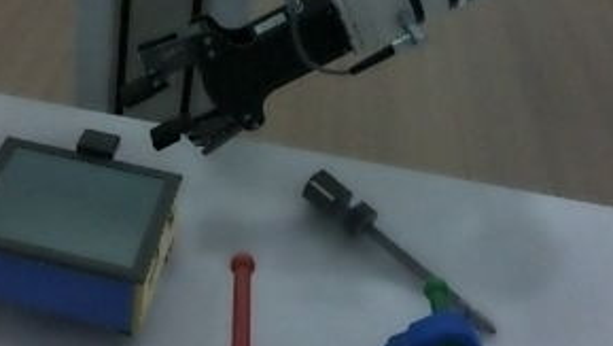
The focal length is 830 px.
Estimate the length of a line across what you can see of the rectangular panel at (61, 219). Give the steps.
Actual size ~ 12.5 cm
Edge pixels: (39, 309), (83, 131)
Size in pixels = sqrt((83 - 39)**2 + (309 - 131)**2) = 183 px
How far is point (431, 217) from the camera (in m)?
0.644
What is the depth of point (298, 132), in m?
1.983
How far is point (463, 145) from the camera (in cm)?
201.2
